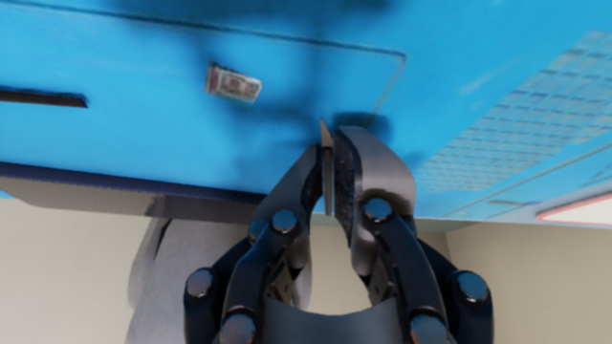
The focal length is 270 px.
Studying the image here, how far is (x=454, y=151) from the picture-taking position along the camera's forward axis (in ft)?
0.453

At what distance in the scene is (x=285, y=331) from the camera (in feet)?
0.217

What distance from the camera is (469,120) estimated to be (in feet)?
0.373

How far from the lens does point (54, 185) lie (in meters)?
0.160

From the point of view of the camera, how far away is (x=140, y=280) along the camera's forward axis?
33.2 cm

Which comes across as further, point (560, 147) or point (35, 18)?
point (560, 147)

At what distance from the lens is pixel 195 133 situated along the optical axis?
0.404 ft

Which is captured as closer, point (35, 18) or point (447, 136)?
point (35, 18)

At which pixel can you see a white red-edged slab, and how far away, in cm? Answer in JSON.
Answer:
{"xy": [578, 210], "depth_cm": 23.0}

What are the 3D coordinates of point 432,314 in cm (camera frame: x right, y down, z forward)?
(2.9, 3.3, 6.1)

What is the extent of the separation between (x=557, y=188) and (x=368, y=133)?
18.1 centimetres

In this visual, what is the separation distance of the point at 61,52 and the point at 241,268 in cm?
8.6

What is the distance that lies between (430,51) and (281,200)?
7.0 cm

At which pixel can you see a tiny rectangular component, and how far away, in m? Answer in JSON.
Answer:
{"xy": [229, 78], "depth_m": 0.089}

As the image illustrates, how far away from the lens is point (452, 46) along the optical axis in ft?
0.260

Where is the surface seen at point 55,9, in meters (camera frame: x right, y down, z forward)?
(-0.065, -0.043, 0.069)

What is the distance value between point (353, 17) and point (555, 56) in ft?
0.217

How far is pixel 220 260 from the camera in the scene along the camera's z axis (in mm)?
92

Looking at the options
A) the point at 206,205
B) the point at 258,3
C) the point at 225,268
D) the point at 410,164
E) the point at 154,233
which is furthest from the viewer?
the point at 154,233
